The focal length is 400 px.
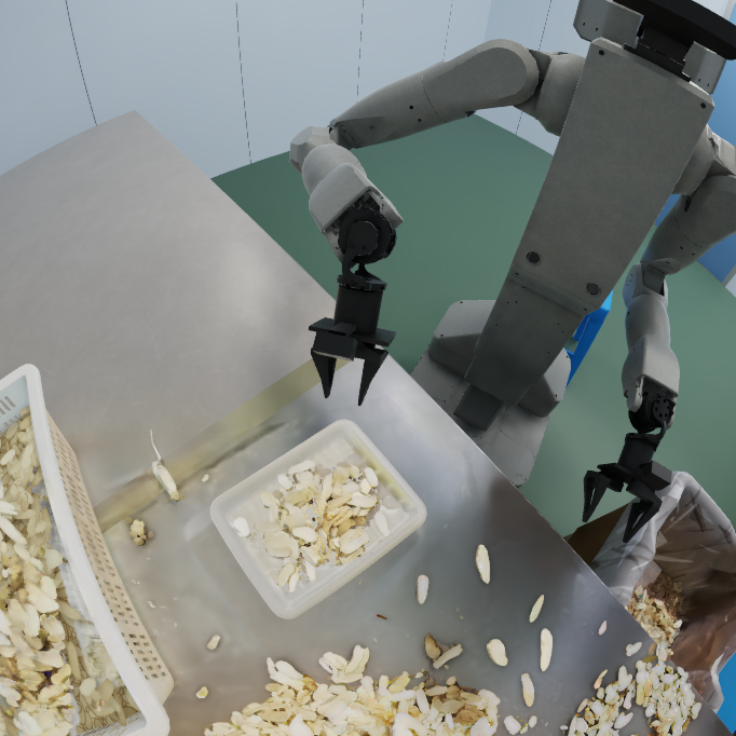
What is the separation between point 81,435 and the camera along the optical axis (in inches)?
23.61

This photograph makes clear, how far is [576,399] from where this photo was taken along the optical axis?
5.324ft

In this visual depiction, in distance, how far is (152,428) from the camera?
62.4 cm

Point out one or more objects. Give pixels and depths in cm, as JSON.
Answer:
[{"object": "plastic tray", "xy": [334, 441], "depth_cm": 63.6}]

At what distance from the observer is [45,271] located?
83.1cm

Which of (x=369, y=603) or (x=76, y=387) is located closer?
(x=369, y=603)

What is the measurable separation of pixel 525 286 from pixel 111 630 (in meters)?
0.865

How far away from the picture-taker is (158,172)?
3.642 feet

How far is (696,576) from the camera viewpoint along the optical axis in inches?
28.85

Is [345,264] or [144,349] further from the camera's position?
[144,349]

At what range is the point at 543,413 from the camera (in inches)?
49.71

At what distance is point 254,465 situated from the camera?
1.995ft

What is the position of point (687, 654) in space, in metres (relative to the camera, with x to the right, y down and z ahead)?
(0.816, 0.716, 0.599)

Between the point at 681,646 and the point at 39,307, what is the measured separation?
6.138 feet

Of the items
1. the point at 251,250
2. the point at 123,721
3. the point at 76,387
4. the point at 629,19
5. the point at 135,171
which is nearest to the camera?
the point at 123,721

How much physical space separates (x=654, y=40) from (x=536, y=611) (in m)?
0.814

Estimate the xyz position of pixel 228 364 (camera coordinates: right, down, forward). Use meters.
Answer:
(-0.257, -0.007, 0.710)

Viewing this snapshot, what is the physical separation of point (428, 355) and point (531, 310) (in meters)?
0.607
